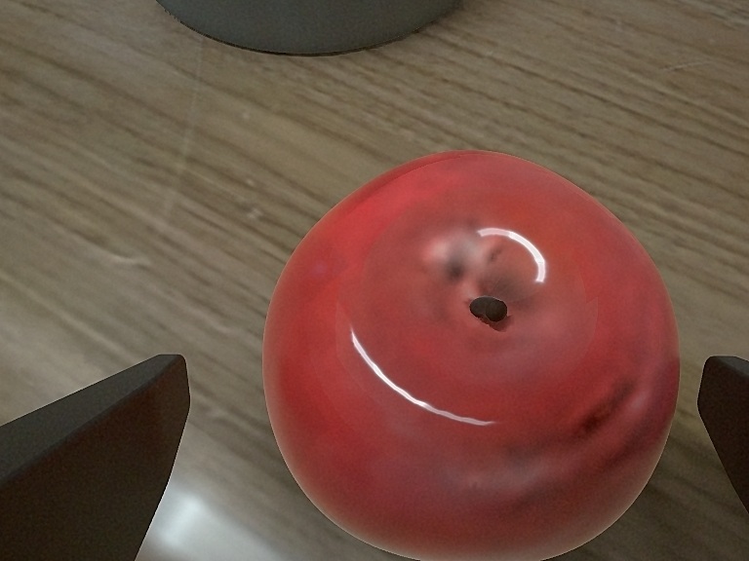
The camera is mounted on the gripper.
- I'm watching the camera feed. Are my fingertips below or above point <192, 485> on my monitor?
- above
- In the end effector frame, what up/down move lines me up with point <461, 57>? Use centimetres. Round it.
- 5 centimeters up
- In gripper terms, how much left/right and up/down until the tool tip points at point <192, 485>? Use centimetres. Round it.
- 5 centimeters left / 4 centimeters down
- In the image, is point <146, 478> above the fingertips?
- no
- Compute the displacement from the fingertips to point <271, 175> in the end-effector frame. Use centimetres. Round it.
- 4 centimeters left / 2 centimeters up / 9 centimeters forward
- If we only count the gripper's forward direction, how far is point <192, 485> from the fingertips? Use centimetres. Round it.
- roughly 3 centimeters
